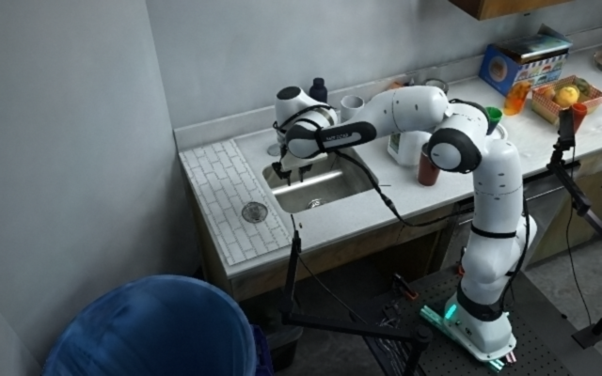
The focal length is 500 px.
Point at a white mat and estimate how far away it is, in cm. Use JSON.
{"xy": [226, 180], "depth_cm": 179.8}
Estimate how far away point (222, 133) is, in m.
1.942
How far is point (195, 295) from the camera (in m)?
1.568
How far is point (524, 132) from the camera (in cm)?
204.0
